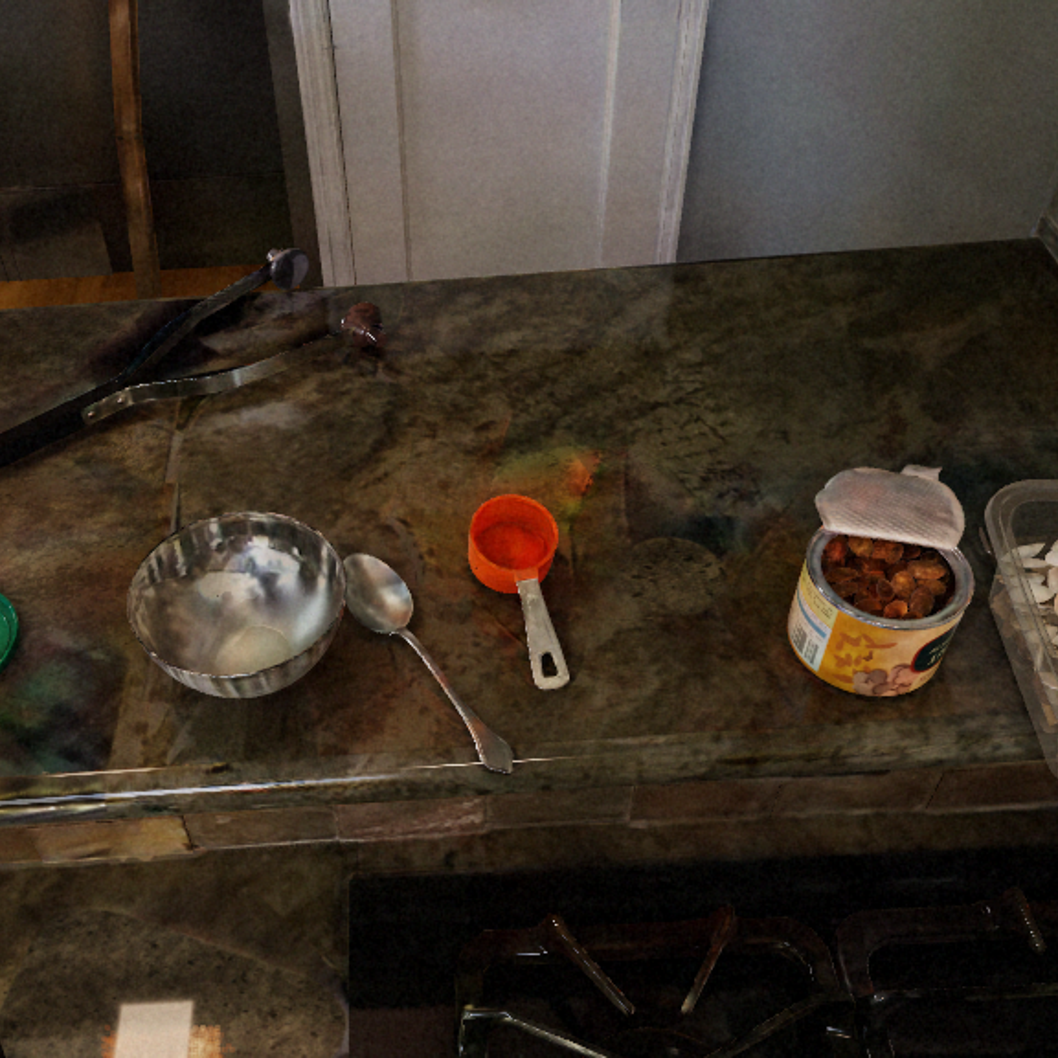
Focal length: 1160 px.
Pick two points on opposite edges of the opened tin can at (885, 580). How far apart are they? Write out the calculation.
Physical span ≈ 14.1 cm
Endpoints: (859, 694), (913, 465)
Apparent span = √((913 - 859)² + (694 - 465)²) = 235 px
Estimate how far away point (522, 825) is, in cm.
78.9
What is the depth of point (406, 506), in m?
0.773
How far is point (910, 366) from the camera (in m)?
0.845
